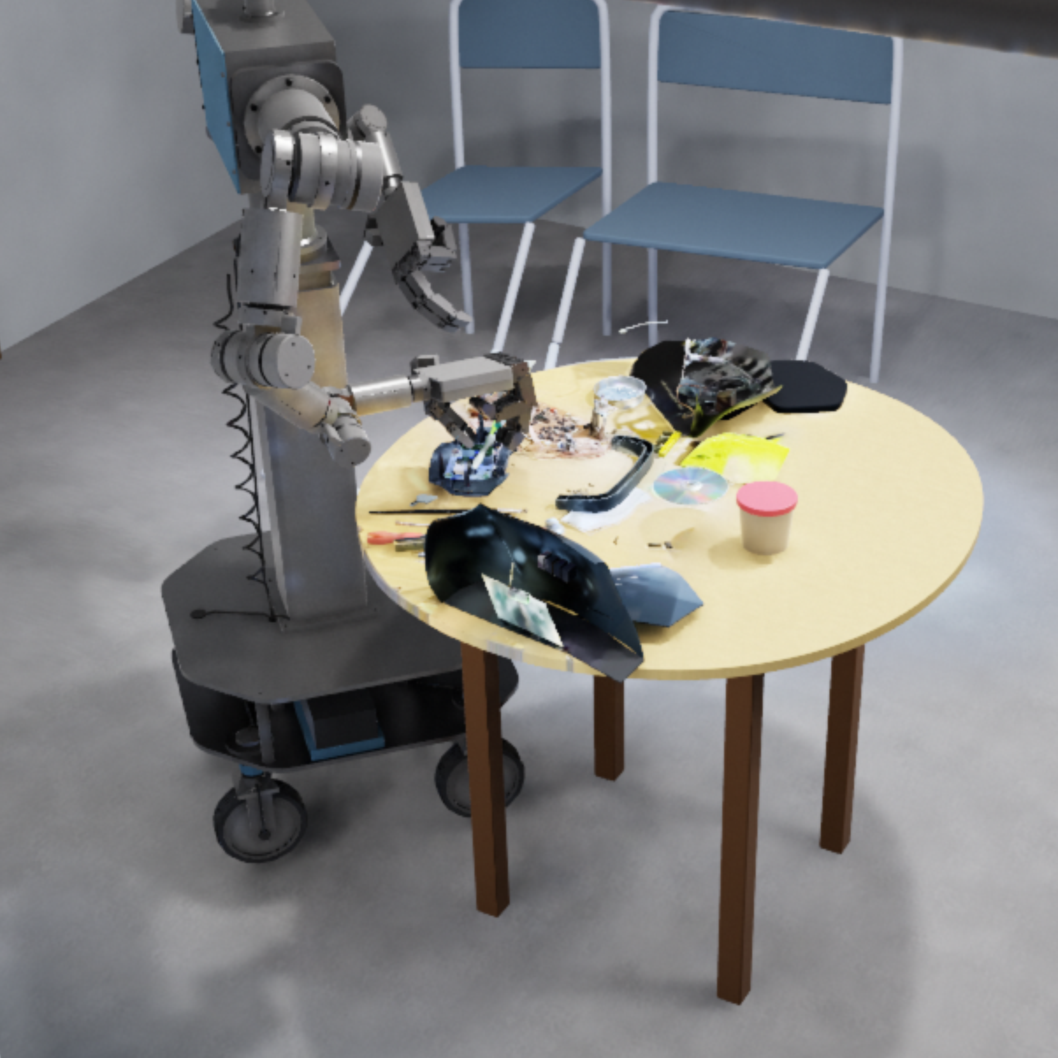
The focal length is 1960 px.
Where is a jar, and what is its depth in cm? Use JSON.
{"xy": [774, 524], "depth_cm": 290.3}
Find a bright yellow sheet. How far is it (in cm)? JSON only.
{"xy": [733, 450], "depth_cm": 315.8}
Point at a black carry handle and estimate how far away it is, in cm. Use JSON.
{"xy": [630, 443], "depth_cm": 320.1}
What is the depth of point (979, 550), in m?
4.471
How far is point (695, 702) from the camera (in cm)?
399.0
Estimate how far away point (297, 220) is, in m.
2.656
